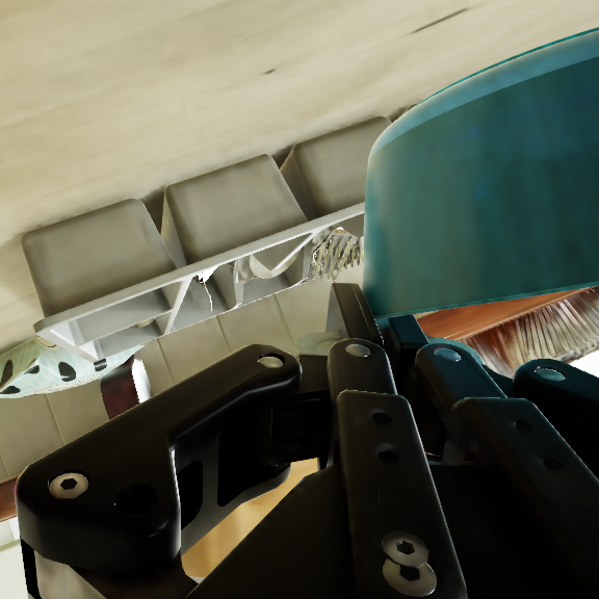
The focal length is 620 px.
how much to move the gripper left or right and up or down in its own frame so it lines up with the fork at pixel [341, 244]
Go 4.0 centimeters right and 7.8 centimeters down.

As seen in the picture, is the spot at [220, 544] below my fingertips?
Yes.

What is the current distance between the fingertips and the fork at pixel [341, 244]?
The fork at pixel [341, 244] is 30.4 centimeters away.

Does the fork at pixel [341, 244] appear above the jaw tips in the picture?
Yes.

